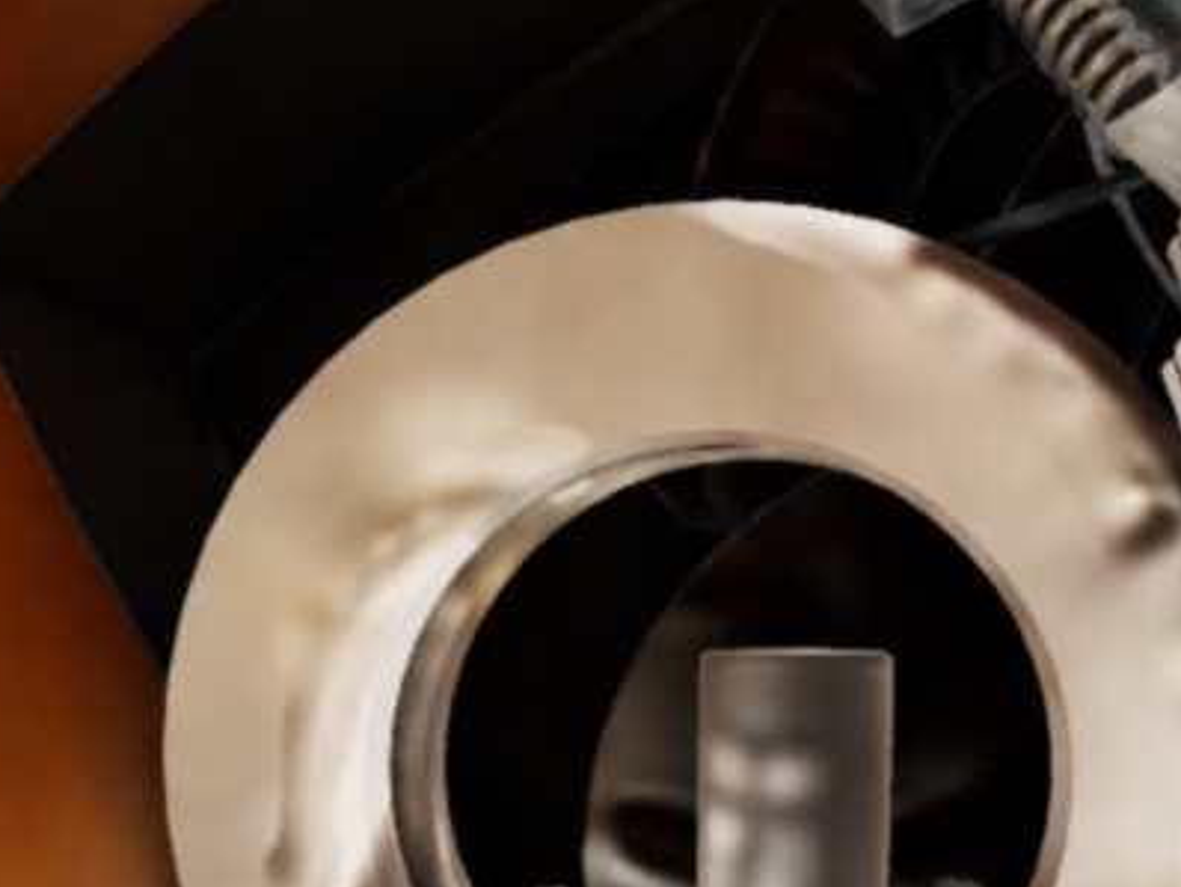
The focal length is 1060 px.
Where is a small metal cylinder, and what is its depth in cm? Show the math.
Pixel: (817, 835)
Edge pixels: (698, 802), (889, 802)
Span in the image = 889 - 698 = 191 px
Actual span: about 1.6 cm
Distance from the camera = focal length * actual span / span in the image = 1060 * 1.6 / 191 = 8.9 cm
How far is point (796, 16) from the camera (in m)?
0.121
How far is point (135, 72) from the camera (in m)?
0.097
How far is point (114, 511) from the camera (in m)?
0.116
